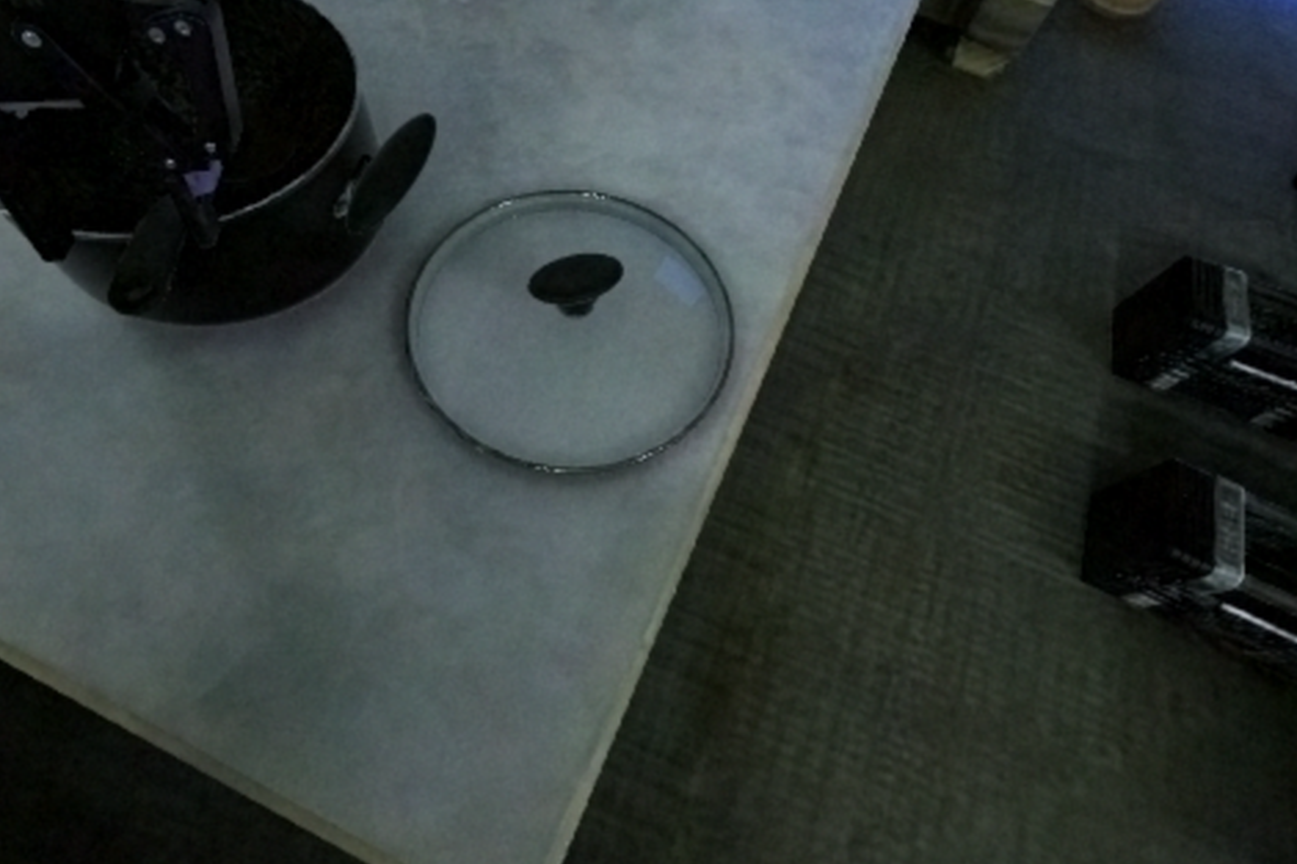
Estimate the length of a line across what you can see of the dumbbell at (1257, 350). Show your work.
Physical size ≈ 19.9 cm
Edges: (1235, 413), (1280, 288)
Size in pixels = sqrt((1280 - 1235)^2 + (413 - 288)^2) = 133 px
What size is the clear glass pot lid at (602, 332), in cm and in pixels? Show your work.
Physical size ≈ 23.1 cm
Edges: (403, 332), (734, 332)
Size in pixels = 734 - 403 = 331 px
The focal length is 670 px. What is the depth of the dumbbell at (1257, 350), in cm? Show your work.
Depth = focal length * physical size / size in pixels = 670 * 19.9 / 133 = 100.2 cm
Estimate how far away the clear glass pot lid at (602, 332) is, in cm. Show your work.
Depth = focal length * physical size / size in pixels = 670 * 23.1 / 331 = 46.8 cm
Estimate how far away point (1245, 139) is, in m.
1.387
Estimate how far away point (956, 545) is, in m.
0.919
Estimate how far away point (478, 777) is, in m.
0.359
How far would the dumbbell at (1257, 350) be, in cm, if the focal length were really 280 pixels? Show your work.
Depth = focal length * physical size / size in pixels = 280 * 19.9 / 133 = 41.9 cm
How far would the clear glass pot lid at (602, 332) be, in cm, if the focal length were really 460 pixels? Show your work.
Depth = focal length * physical size / size in pixels = 460 * 23.1 / 331 = 32.1 cm
